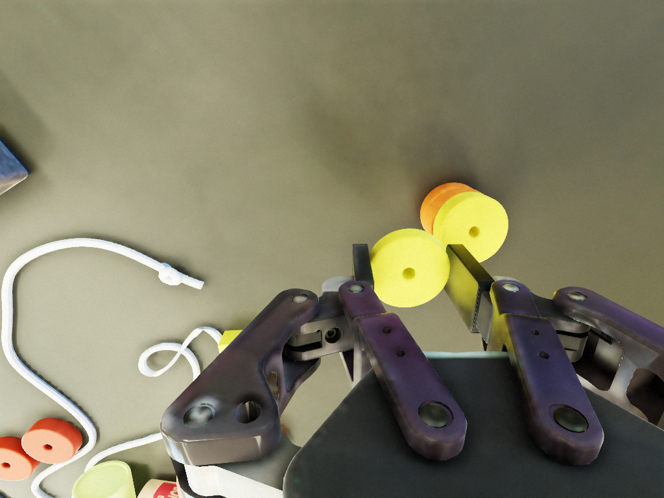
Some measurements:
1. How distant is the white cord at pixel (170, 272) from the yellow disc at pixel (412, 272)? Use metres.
I'd say 0.137 metres.
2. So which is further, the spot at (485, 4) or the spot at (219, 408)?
The spot at (485, 4) is further away.
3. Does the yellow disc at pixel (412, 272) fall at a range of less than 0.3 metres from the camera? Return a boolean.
true
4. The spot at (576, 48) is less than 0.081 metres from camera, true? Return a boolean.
false
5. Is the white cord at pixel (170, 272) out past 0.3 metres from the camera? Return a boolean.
false
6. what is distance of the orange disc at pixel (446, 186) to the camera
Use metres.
It's about 0.199 metres away.
